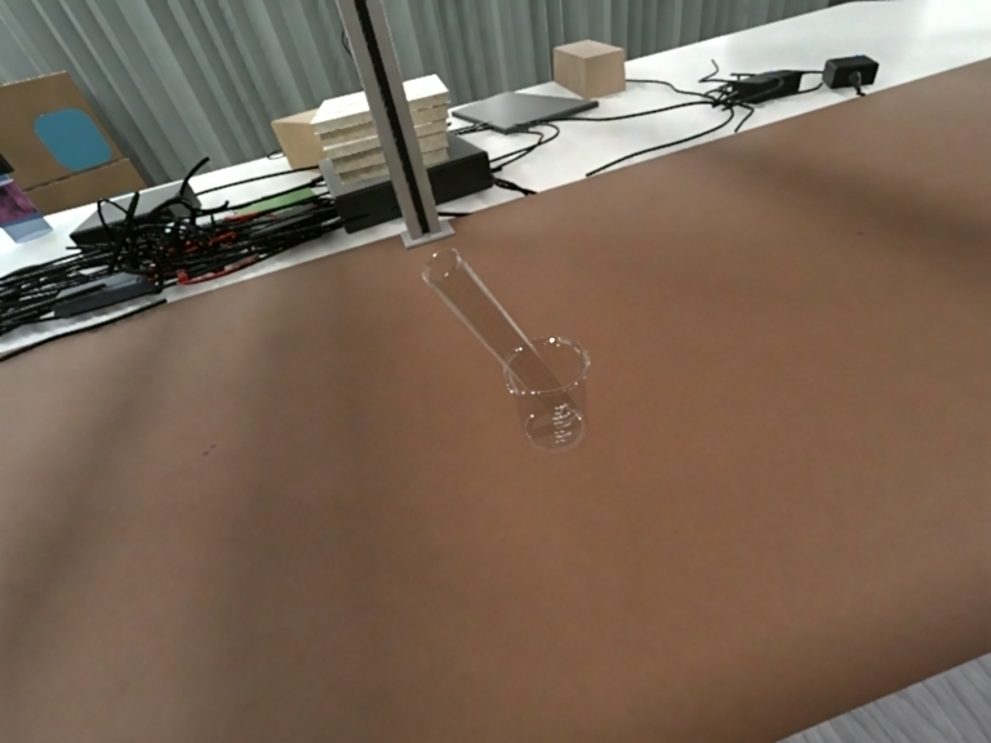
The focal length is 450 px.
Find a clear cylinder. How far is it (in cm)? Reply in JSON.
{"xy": [470, 294], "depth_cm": 19.3}
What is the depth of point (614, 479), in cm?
26.0
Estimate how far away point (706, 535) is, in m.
0.226
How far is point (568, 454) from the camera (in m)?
0.278
